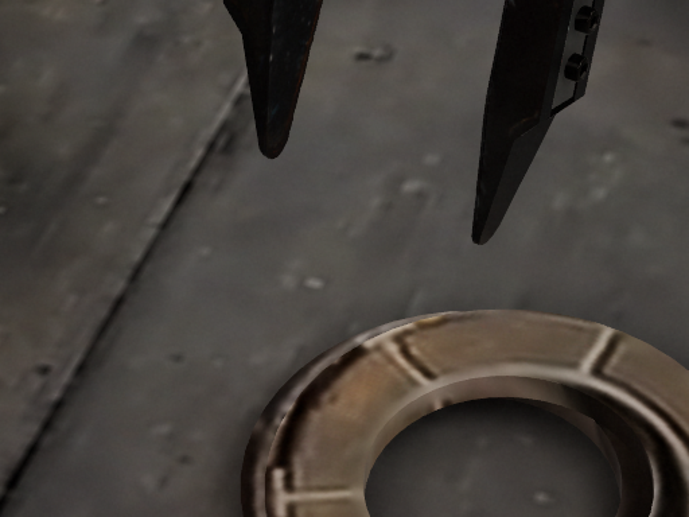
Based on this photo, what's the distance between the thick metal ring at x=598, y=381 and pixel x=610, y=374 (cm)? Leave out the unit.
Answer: 0.3
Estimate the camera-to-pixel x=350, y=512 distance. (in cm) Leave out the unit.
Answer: 50.6
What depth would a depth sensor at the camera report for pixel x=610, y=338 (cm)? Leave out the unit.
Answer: 54.0
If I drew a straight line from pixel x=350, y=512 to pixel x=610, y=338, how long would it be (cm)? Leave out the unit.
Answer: 7.6
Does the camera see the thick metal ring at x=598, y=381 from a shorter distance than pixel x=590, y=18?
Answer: No
